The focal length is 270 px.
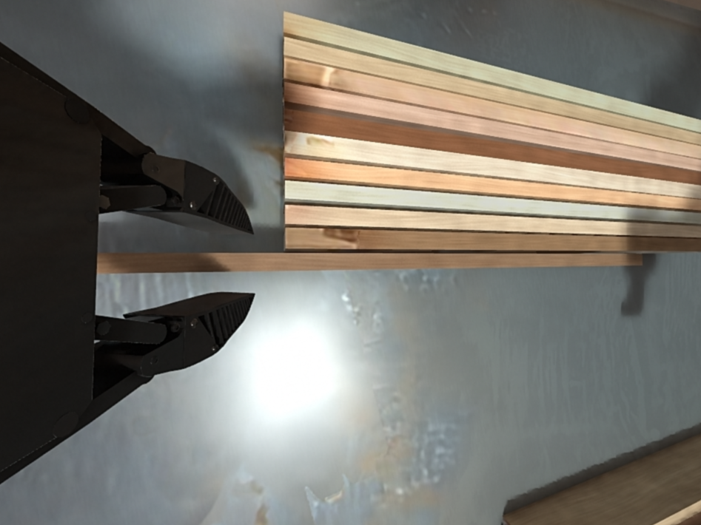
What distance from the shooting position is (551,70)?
326 mm

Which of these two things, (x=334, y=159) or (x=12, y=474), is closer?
(x=12, y=474)

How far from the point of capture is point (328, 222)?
195mm

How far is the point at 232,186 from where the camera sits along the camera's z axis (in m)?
0.238

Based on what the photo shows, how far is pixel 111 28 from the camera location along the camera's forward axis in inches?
8.51

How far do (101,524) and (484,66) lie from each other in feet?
1.559

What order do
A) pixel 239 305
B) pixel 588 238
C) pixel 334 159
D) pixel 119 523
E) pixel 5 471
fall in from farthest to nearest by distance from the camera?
1. pixel 588 238
2. pixel 119 523
3. pixel 334 159
4. pixel 239 305
5. pixel 5 471

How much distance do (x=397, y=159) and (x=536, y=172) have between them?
13.6cm

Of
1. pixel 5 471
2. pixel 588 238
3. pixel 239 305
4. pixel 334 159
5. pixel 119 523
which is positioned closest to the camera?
pixel 5 471

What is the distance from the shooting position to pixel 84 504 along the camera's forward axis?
214mm

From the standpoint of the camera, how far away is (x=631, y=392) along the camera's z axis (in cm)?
36.1

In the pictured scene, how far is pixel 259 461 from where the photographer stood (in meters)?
0.244

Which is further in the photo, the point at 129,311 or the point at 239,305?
the point at 129,311

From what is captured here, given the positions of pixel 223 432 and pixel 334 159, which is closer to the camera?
pixel 334 159

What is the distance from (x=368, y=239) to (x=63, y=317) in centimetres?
16.2

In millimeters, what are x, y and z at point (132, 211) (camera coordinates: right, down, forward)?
(-92, -22, 119)

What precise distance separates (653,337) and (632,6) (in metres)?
0.460

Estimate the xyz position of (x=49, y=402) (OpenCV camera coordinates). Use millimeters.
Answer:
(-64, 30, 61)

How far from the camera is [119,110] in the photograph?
0.714ft

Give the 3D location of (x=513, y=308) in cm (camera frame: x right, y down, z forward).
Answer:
(18.9, 5.2, 31.2)

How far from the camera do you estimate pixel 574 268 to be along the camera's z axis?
0.335 metres

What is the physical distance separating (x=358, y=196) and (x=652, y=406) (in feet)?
1.677

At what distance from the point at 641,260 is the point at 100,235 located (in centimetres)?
49.8
